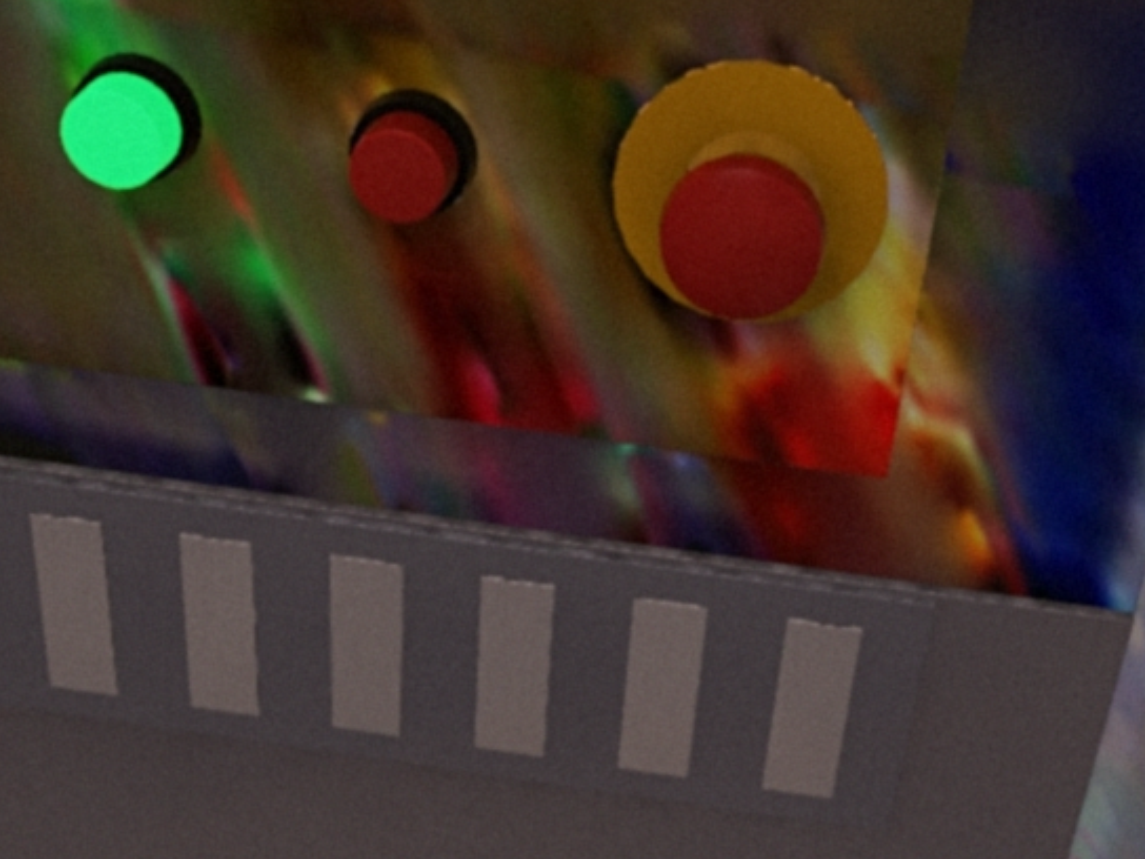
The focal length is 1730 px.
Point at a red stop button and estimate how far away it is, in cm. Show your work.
Position in the image: (400, 186)
Opposite edges: (379, 216), (427, 120)
Apparent size = √((427 − 379)² + (216 − 120)²) = 107 px
Physical size ≈ 2.7 cm
Distance from the camera = focal length × physical size ÷ apparent size = 1730 × 2.7 ÷ 107 = 43.7 cm
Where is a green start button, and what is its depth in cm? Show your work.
Position in the image: (129, 137)
Opposite edges: (78, 166), (164, 94)
Apparent size = √((164 − 78)² + (166 − 94)²) = 112 px
Physical size ≈ 2.9 cm
Distance from the camera = focal length × physical size ÷ apparent size = 1730 × 2.9 ÷ 112 = 44.8 cm
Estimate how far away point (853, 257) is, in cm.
45.6
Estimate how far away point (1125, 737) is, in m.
0.532
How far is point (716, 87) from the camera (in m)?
0.437
